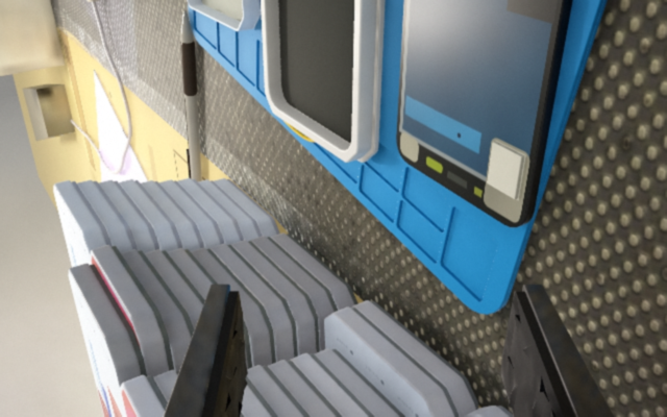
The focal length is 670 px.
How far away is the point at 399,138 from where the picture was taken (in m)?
0.274

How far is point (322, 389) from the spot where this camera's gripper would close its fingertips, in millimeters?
170

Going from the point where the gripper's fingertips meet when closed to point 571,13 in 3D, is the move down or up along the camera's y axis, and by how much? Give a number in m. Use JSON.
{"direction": "up", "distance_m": 0.083}

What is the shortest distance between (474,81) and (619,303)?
0.086 meters

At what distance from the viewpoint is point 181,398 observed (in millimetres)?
113

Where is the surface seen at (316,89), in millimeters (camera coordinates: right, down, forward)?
(-8, -57, 322)

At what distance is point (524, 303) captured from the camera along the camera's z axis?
0.136 m

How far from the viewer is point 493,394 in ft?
0.921

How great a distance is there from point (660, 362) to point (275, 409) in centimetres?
15.6

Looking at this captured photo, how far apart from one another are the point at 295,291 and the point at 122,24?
0.388 metres

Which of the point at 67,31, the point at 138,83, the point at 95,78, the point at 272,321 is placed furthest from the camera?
the point at 67,31

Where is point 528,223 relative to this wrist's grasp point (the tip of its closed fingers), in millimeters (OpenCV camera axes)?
(58, -22, 83)

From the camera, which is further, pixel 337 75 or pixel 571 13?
pixel 337 75

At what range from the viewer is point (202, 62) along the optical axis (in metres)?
0.469

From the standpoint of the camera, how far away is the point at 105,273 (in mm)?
331

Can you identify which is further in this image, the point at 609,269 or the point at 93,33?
the point at 93,33

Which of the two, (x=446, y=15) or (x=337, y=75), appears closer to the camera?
(x=446, y=15)

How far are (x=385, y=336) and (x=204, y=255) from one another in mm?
122

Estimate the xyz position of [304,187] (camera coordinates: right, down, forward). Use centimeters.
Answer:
(-1.6, -1.2, 38.3)

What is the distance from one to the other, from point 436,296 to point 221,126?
23.5cm

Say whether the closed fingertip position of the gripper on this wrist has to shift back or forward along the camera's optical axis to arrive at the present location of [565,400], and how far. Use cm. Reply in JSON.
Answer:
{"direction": "back", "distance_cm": 3.3}

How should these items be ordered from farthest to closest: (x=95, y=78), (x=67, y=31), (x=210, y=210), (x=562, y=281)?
(x=67, y=31) > (x=95, y=78) > (x=210, y=210) > (x=562, y=281)

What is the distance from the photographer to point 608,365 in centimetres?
22.1

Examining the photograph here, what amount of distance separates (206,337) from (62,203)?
316 millimetres

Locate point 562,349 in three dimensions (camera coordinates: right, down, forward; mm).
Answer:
(42, 26, 124)

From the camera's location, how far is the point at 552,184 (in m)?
0.221

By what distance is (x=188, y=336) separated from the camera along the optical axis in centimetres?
30.8
